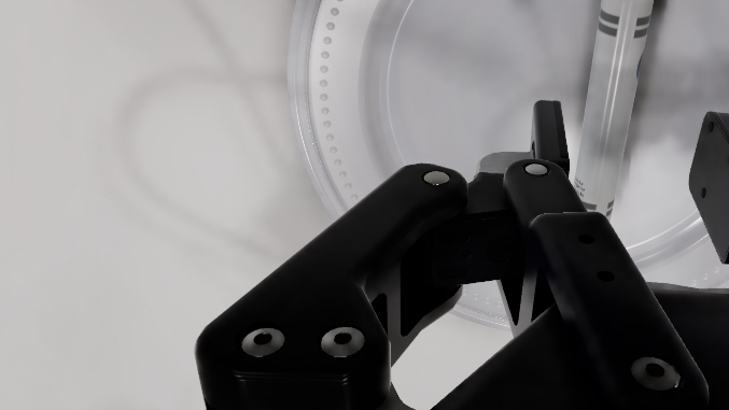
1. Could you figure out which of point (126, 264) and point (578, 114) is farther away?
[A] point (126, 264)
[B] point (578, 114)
[A] point (126, 264)
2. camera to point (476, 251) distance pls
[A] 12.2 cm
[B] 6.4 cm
[A] 12.2 cm
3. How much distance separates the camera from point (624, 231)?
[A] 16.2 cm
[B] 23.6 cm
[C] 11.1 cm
[B] 23.6 cm
